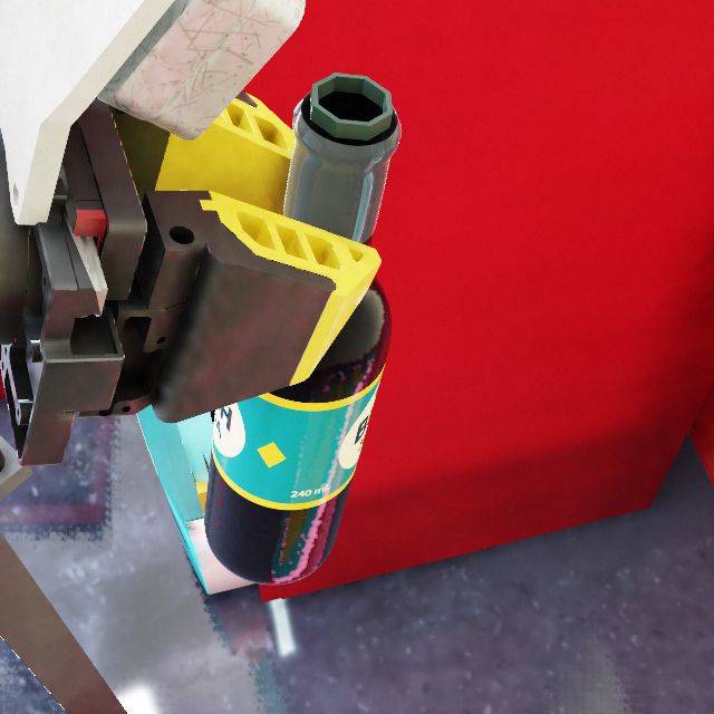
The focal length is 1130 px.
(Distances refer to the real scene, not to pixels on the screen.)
range pixel column 270, row 205 to pixel column 95, row 177:
8 centimetres
range pixel column 20, row 513 to pixel column 57, row 490:
6 centimetres
range pixel column 520, row 156 to pixel column 12, row 692:
100 centimetres
pixel column 95, row 177 observed depth:
25 centimetres
